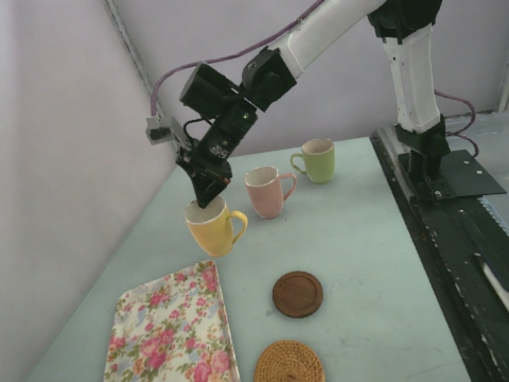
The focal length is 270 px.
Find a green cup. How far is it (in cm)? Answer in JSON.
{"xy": [321, 156], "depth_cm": 66.6}
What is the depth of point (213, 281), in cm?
55.2
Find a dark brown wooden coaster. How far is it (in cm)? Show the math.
Pixel: (299, 300)
Opposite edges: (272, 294), (323, 294)
Span in pixels = 323 − 272 = 51 px
True span ≈ 9.0 cm
Distance = focal length × true span ÷ span in pixels = 270 × 9.0 ÷ 51 = 47.6 cm
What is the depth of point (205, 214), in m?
0.548
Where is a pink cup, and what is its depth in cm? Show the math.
Pixel: (269, 208)
Opposite edges: (244, 176), (286, 200)
Span in pixels = √((286 − 244)² + (200 − 176)²) = 48 px
True span ≈ 11.8 cm
Distance = focal length × true span ÷ span in pixels = 270 × 11.8 ÷ 48 = 66.4 cm
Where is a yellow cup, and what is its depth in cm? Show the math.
Pixel: (210, 229)
Opposite edges: (187, 205), (236, 241)
Span in pixels = √((236 − 187)² + (241 − 205)²) = 61 px
True span ≈ 11.7 cm
Distance = focal length × true span ÷ span in pixels = 270 × 11.7 ÷ 61 = 51.8 cm
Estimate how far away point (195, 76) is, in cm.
38.5
